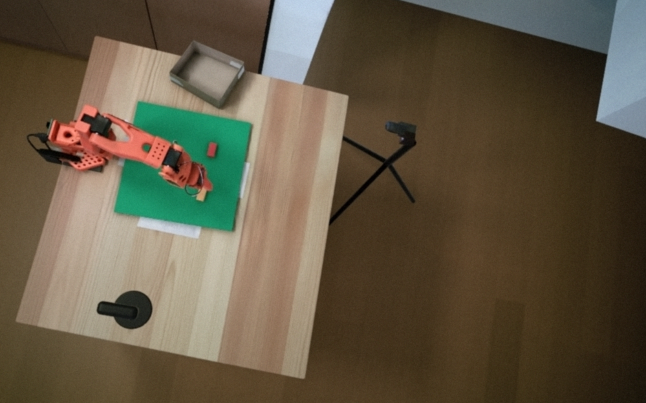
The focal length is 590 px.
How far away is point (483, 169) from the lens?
2249mm

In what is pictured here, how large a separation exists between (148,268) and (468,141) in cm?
142.0

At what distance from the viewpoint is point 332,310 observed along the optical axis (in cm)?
205.3

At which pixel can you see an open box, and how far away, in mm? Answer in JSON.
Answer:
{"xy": [198, 78], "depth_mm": 1347}

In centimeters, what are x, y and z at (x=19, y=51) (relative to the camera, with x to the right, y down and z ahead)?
(-104.3, -51.6, 201.7)

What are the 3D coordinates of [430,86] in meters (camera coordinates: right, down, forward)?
(0.416, -0.447, 2.270)

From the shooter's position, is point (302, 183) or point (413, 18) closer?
point (302, 183)

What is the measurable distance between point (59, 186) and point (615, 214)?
79.66 inches

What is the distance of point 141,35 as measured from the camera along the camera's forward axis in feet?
5.73

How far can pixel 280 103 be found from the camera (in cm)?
137.5

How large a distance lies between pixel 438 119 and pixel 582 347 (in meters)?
1.01

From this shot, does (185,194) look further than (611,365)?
No

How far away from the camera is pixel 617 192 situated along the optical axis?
2335 millimetres

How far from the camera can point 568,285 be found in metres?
2.23

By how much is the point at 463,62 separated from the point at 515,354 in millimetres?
1135

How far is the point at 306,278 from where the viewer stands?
131.4 centimetres

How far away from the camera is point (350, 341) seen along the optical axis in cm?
204.6

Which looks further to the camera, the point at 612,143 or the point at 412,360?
the point at 612,143
